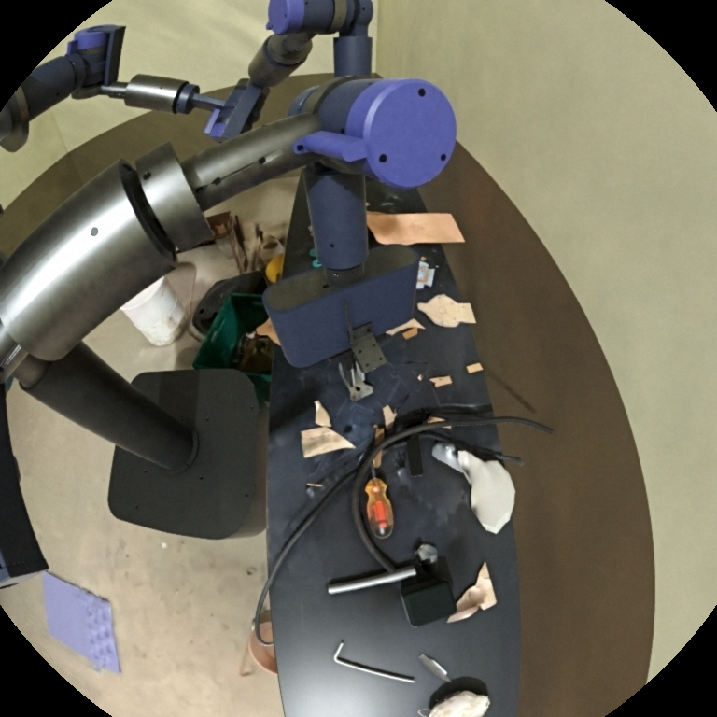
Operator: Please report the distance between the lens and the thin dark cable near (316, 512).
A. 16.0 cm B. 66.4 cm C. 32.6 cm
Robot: C.
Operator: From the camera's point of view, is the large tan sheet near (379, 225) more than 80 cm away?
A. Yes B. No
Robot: B.
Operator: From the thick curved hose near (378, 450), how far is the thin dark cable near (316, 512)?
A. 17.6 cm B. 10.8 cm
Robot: B.
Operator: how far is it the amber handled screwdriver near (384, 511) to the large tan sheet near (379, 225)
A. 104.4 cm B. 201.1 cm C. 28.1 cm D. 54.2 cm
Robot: D.
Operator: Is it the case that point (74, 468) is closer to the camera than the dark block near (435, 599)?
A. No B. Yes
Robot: A.
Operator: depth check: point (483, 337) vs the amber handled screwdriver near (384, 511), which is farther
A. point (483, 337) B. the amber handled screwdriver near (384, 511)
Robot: A.
